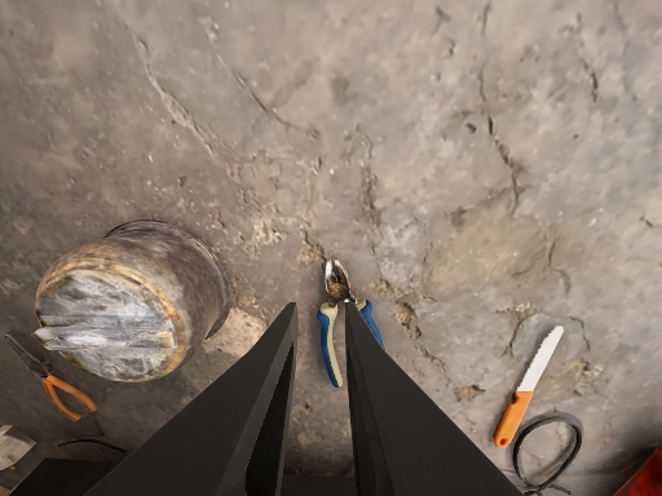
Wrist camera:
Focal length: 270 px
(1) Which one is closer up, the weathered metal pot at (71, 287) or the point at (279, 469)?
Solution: the point at (279, 469)
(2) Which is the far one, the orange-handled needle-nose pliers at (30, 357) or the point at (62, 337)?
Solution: the orange-handled needle-nose pliers at (30, 357)
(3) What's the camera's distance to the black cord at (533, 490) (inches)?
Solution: 15.8 inches
